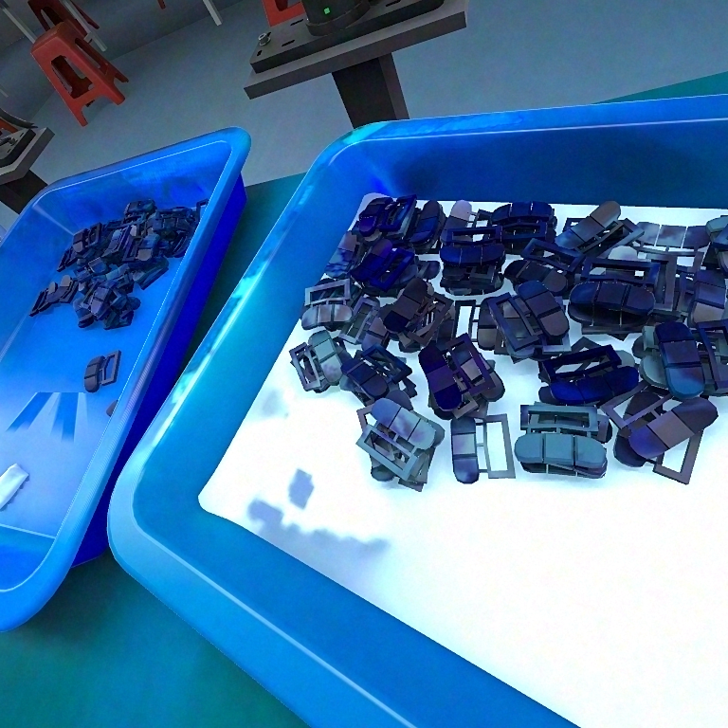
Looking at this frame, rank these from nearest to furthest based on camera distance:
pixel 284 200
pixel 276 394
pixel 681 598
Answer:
pixel 681 598 < pixel 276 394 < pixel 284 200

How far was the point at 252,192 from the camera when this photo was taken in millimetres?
336

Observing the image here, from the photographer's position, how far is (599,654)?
12.6 cm

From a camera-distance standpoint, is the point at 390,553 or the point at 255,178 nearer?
the point at 390,553

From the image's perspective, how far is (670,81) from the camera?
1179mm

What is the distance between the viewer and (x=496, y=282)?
7.44 inches

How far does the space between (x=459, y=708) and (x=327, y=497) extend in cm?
8.7

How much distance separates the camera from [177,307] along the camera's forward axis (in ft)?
0.757

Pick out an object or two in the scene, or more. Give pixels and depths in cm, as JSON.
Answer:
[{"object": "blue tray", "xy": [202, 557], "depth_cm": 15.6}, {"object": "small white scrap", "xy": [17, 475], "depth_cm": 26.4}]

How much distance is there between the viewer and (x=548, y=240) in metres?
0.193

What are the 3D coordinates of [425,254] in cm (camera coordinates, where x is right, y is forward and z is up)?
(3.4, 22.7, 6.0)

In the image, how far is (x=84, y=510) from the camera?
0.603 feet

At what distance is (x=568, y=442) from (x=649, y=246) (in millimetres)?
106

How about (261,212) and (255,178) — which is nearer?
(261,212)

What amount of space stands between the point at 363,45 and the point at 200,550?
0.422m

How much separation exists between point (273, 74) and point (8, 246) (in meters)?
0.297

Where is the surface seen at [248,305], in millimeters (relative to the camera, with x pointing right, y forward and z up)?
(-60, 214, 30)

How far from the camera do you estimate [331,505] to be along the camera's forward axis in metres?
0.179
